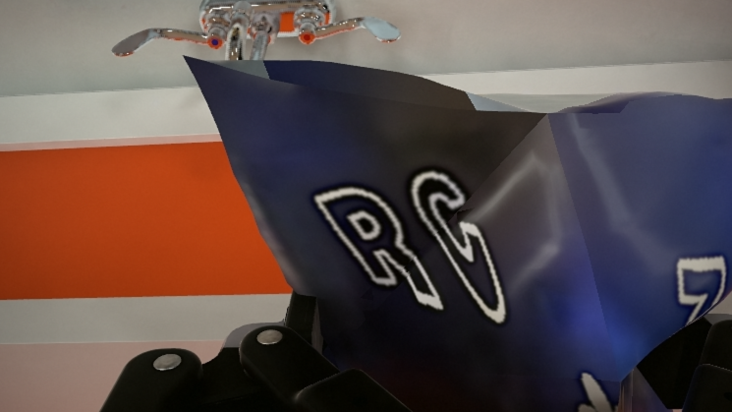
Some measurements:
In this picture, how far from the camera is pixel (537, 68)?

29.4 in.

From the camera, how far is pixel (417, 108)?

4.2 in.

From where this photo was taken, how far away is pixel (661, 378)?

5.3 in.

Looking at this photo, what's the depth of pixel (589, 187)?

4.3 in.

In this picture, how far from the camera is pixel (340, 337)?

5.9 in.

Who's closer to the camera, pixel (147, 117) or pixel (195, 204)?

Pixel (195, 204).

